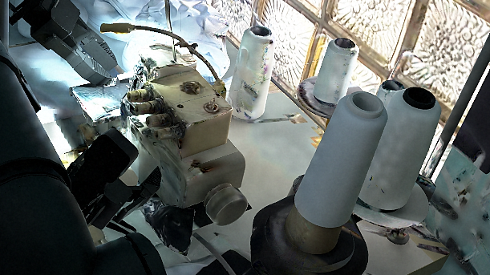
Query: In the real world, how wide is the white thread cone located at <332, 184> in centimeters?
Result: 6.0 centimeters
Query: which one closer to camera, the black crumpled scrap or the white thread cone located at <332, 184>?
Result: the white thread cone
